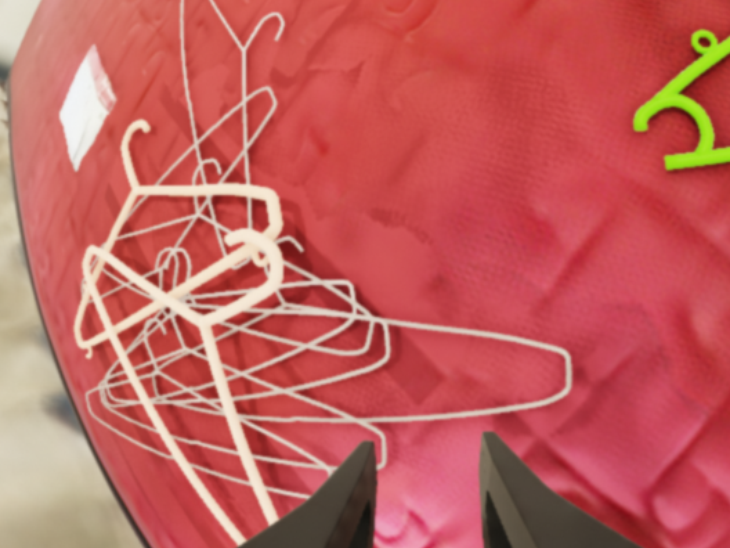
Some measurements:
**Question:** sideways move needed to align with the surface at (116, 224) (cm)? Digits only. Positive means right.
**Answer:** -33

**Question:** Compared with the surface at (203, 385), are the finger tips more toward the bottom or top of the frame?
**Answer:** bottom

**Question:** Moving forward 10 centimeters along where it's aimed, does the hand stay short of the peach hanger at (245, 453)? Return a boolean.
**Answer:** true

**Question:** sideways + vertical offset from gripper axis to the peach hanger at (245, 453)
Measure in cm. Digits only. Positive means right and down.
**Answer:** (-13, 15)

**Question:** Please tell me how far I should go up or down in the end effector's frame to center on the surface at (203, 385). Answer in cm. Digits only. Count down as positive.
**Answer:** 13

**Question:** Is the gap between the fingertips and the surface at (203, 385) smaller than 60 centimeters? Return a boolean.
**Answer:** true

